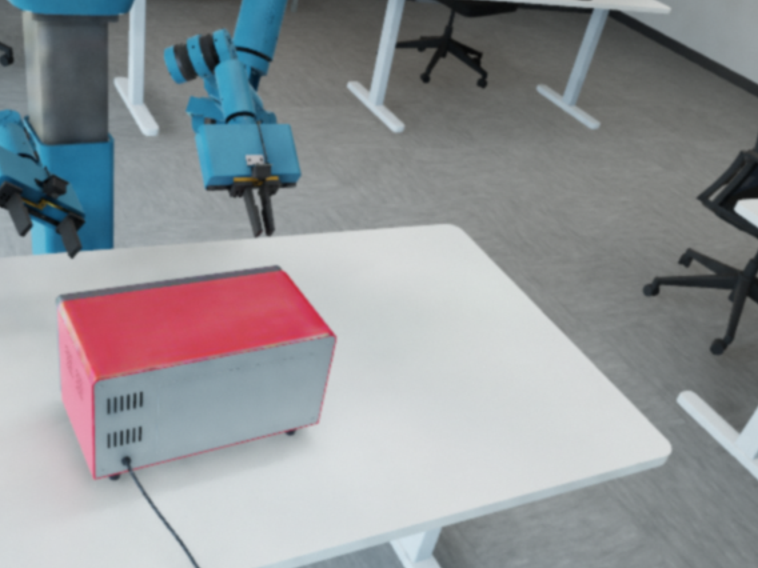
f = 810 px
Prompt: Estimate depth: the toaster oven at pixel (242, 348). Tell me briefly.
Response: Estimated at 1044mm.

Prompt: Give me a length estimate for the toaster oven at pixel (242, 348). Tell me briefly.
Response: I'd say 372mm.

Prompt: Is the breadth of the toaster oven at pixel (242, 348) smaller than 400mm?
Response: yes

